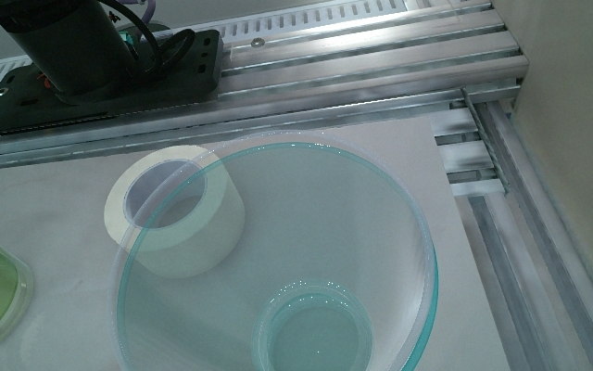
### Roughly how far is the surface at x=448, y=185 from the surface at x=227, y=57 in the actual scene?
Somewhere around 21.0 centimetres.

### Check: the surface at x=560, y=249 nearer than 10 centimetres to camera? Write 1 for yes and 0 for no.
0

### Okay, how far behind the surface at x=456, y=138 does the surface at x=107, y=132 sit?
The gap is 4.8 centimetres.

